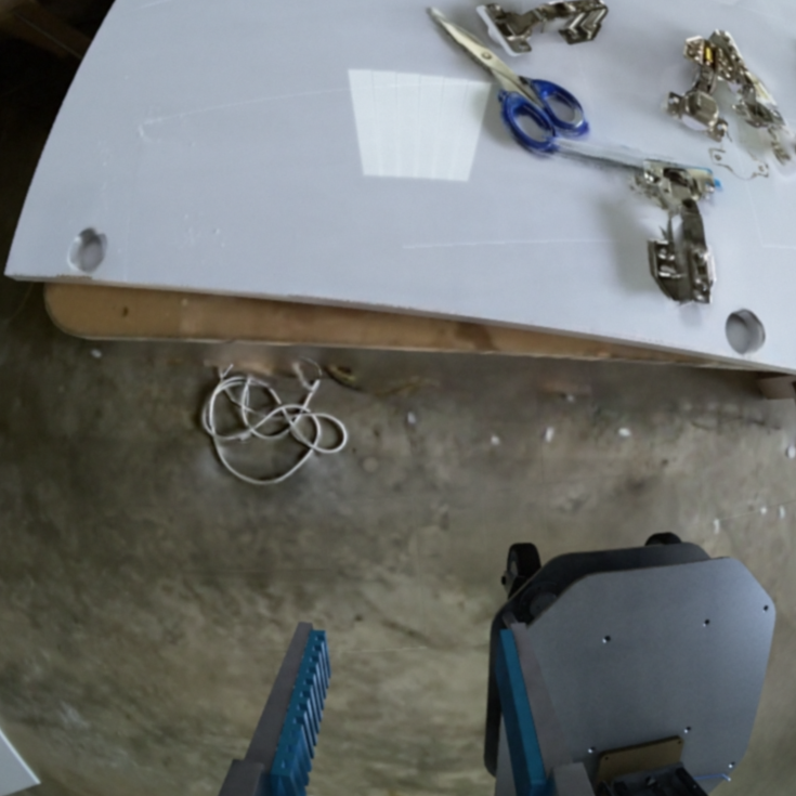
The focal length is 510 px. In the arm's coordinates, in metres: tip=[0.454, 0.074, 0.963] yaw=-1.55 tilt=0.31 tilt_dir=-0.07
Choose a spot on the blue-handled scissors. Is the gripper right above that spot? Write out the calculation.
Blue-handled scissors: at (518, 86)
Going straight down, the gripper lands at: (406, 453)
Error right in the picture ≈ 0.084 m
Error up in the picture ≈ 0.324 m
Picture right, in the arm's axes = (cos(yaw), sin(yaw)) = (cos(-1.55), sin(-1.55)) = (0.021, -1.000)
Picture up, in the arm's axes = (-sin(yaw), cos(yaw)) = (1.000, 0.021)
Move = error right × picture right + error up × picture up = 0.084 × (0.021, -1.000) + 0.324 × (1.000, 0.021) = (0.326, -0.077) m
Goal = tip + move = (0.454, 0.074) + (0.326, -0.077) = (0.780, -0.003) m
Distance to move = √(0.326² + (-0.077)²) = 0.335 m
Lined up (within 0.02 m)? 0.335 ≥ 0.02, so no
